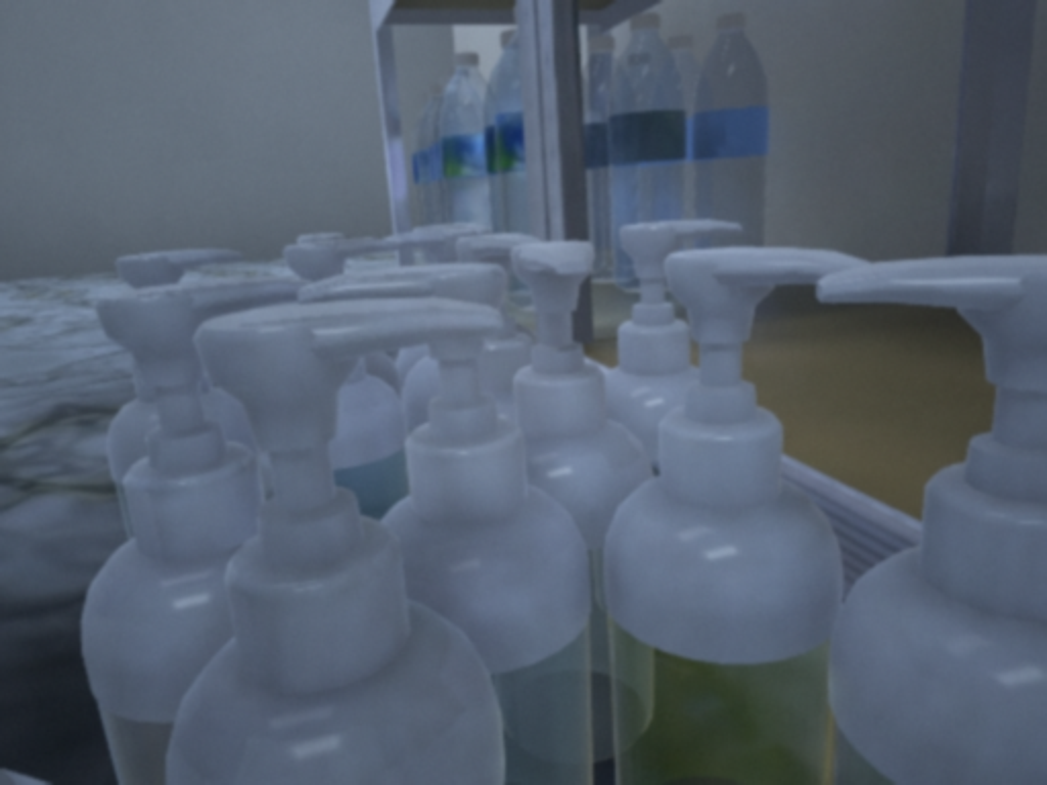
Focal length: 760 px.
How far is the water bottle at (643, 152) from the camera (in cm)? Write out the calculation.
True span: about 7.9 cm
Opposite edges: (609, 152), (687, 152)
Span in the image = 687 - 609 = 78 px
Depth = focal length * true span / span in the image = 760 * 7.9 / 78 = 77.0 cm
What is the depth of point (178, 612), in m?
0.15
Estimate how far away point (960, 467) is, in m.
0.13
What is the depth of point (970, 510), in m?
0.12
